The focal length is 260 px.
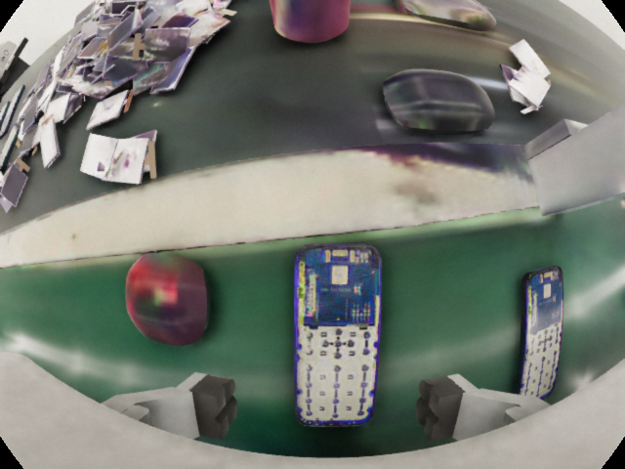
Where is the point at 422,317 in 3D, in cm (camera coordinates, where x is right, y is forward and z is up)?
(6.8, 14.3, -5.1)

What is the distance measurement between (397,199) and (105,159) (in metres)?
0.22

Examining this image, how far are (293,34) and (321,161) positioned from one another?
4.44 inches

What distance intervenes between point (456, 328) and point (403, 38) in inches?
9.19

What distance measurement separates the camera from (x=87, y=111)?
175 millimetres

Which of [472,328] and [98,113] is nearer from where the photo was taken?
[472,328]

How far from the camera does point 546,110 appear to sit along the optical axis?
155 millimetres

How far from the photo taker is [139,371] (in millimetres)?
145

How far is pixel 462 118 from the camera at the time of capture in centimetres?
13.9

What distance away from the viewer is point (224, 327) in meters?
0.15

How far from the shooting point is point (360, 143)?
0.510 ft

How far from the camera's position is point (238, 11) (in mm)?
180

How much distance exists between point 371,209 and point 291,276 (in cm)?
6.2

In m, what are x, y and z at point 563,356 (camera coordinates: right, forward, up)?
(0.224, 0.130, -0.108)

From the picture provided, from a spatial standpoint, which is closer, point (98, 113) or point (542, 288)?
point (542, 288)

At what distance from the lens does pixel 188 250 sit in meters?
0.15
